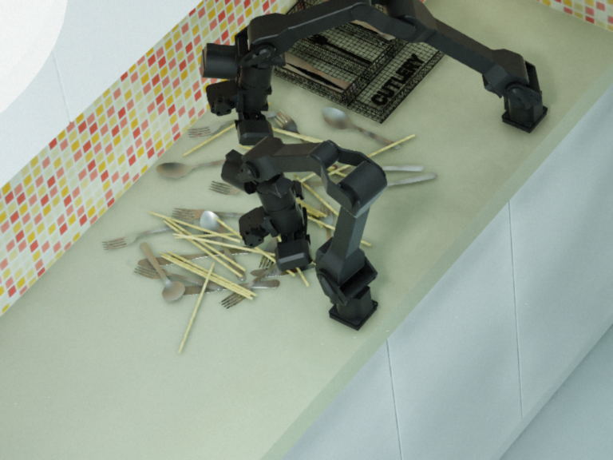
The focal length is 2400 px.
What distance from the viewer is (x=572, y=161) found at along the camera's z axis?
470.5 cm

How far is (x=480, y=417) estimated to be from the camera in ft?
15.91

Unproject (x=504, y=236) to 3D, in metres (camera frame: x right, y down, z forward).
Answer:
(0.377, 0.013, 4.585)

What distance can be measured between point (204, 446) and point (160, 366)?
0.659ft

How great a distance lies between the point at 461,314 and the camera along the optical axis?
4571 millimetres

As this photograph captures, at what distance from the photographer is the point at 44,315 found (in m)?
4.31

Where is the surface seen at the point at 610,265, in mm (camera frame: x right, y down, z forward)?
(642, 75, 5083)

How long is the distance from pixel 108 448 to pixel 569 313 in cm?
128.5

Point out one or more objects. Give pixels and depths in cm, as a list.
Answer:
- silver spoon [163, 169]: 451.3 cm
- silver knife [288, 57]: 469.1 cm

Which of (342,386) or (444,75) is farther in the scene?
(444,75)

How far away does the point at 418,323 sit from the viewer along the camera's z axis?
443.2cm

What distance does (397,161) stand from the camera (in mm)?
4481

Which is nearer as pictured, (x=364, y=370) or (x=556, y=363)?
(x=364, y=370)

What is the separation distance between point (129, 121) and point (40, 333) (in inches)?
16.99

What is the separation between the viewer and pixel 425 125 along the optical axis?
4537 mm

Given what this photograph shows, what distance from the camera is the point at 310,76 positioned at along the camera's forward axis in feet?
15.29

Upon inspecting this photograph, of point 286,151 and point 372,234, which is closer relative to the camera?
point 286,151

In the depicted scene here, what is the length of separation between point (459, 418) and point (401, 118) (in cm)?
63.3
